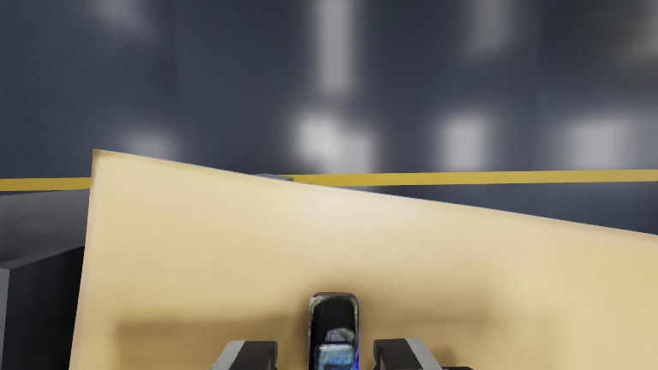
<question>How should I move — left/right, up/down — so the gripper aims at the point at (44, 215)? Reply in plain English.</question>
<answer>Just 21.1 cm left and 4.1 cm up.</answer>
<question>Specify the displacement of the fingertips to the point at (545, 235), resolved along the gripper's left-right, up-down and forward-back axes. Reply in plain English.</question>
<answer>It needs 10.4 cm right, 3.6 cm up and 3.3 cm forward.</answer>
<question>I want to point straight at the point at (169, 245). In my camera view, up or down? Reply in plain English.</question>
<answer>Up, in the camera frame.</answer>
<question>Tell me the sideways distance I'd have to cover to line up with the point at (169, 245). Reply in plain English.</question>
<answer>Roughly 7.0 cm left.</answer>
<question>How far away from the viewer does the point at (44, 215) sit? Reply in plain English.</question>
<answer>Somewhere near 18.6 cm.</answer>
<question>camera to the point at (169, 245) distance pls
Reply in plain English.</question>
<answer>11.2 cm, roughly.</answer>
